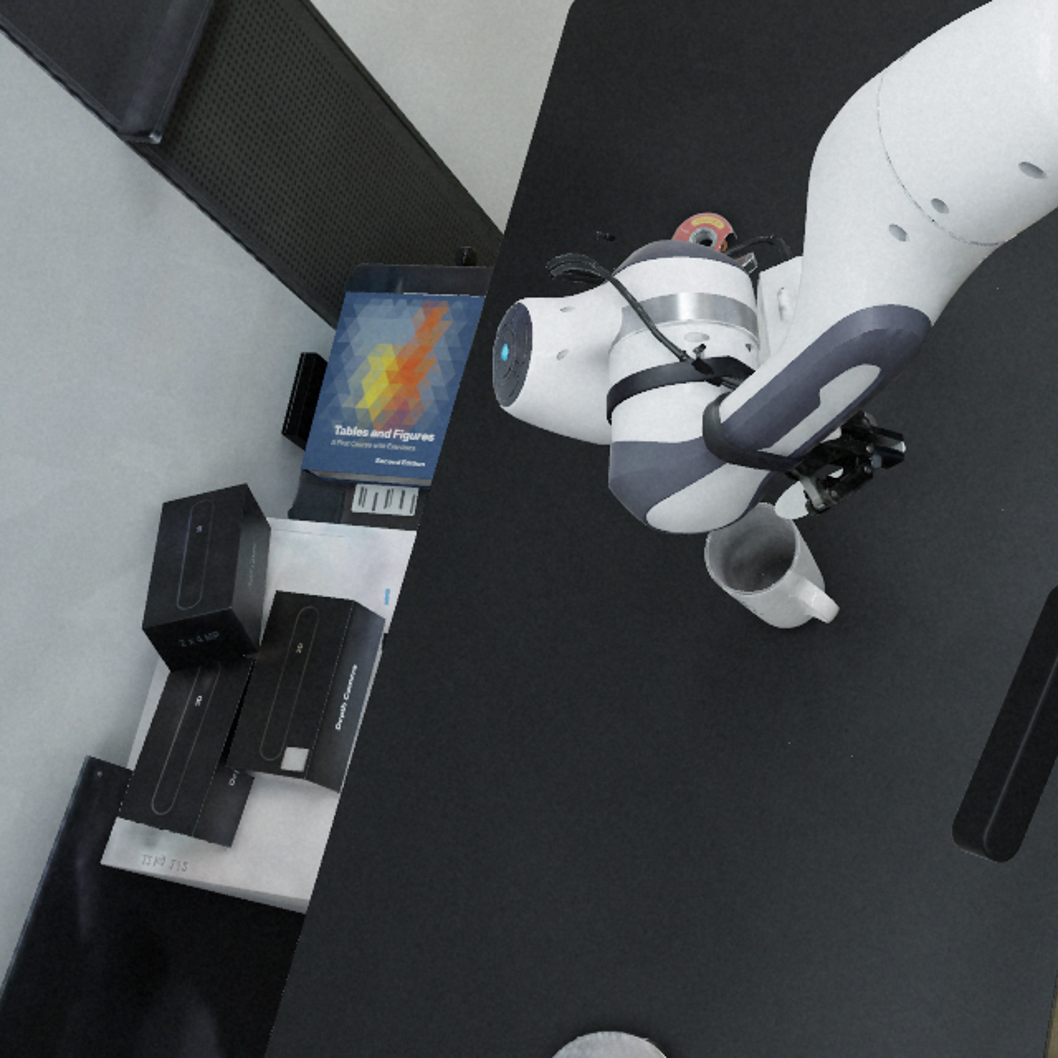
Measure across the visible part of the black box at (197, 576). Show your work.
True span ≈ 12.5 cm
Endpoints: (150, 572), (265, 583)
Apparent span = √((265 − 150)² + (583 − 572)²) = 116 px
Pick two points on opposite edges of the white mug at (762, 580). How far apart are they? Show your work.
True span ≈ 7.9 cm
Endpoints: (734, 597), (809, 553)
Apparent span = √((809 − 734)² + (597 − 553)²) = 87 px
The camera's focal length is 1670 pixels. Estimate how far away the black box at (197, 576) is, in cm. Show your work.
Distance = focal length × true span / apparent span = 1670 × 12.5 / 116 = 180.0 cm
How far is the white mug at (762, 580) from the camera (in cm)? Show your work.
Distance = focal length × true span / apparent span = 1670 × 7.9 / 87 = 151.6 cm
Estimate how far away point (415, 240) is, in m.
2.34
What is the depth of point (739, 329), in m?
1.03
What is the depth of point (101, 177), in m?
1.76
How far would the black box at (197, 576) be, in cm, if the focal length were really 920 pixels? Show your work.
Distance = focal length × true span / apparent span = 920 × 12.5 / 116 = 99.1 cm
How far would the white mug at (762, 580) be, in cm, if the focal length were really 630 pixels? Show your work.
Distance = focal length × true span / apparent span = 630 × 7.9 / 87 = 57.2 cm
